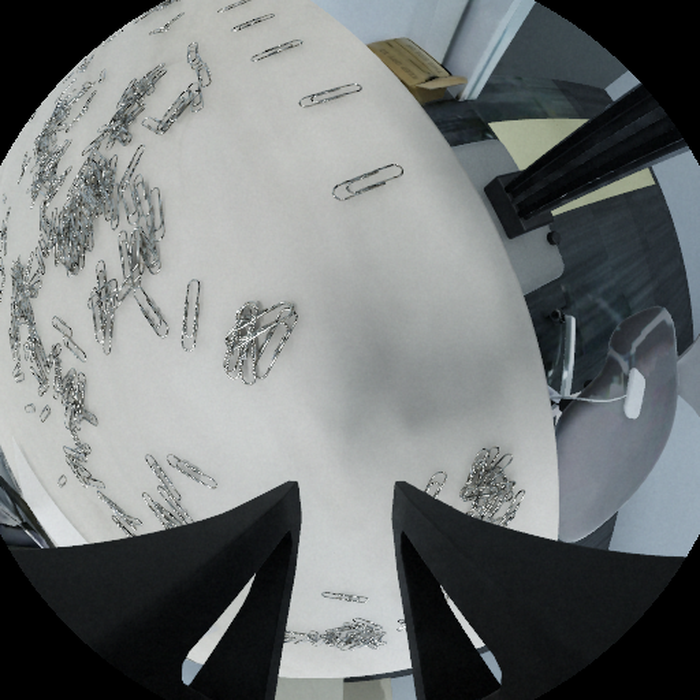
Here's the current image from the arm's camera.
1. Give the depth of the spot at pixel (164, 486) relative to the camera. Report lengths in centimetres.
about 10.3 centimeters
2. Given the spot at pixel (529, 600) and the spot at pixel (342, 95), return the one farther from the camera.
the spot at pixel (342, 95)
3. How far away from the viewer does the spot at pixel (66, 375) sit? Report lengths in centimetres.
about 9.6 centimeters
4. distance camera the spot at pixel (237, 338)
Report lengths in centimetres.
about 9.2 centimeters
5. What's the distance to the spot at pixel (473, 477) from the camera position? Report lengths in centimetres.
about 10.0 centimeters
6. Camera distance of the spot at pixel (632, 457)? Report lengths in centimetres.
about 36.2 centimeters
